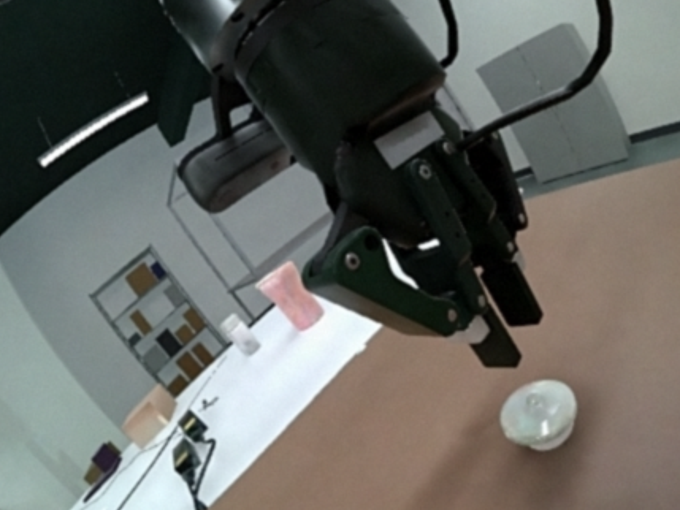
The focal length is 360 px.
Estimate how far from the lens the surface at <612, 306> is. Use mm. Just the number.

242

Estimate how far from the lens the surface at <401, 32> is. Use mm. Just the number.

113

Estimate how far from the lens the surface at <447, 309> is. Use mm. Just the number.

129

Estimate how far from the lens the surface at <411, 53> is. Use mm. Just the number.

112

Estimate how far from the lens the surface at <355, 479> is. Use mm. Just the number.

266

